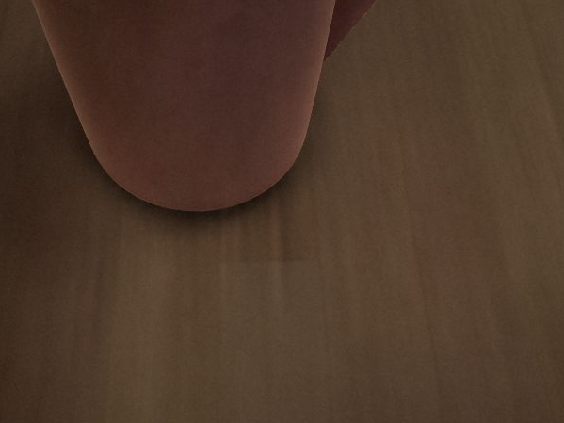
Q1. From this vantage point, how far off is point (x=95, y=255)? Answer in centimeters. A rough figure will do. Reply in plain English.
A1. Point (x=95, y=255) sits about 21 centimeters away.

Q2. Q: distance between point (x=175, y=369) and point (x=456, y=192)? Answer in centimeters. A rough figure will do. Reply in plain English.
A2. Looks like 11 centimeters.

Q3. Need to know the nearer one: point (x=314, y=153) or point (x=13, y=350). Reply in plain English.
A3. Point (x=13, y=350), I think.

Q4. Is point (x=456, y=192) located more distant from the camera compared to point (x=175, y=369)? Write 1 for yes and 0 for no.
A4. 1

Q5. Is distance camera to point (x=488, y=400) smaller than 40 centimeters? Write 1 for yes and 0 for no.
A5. 1

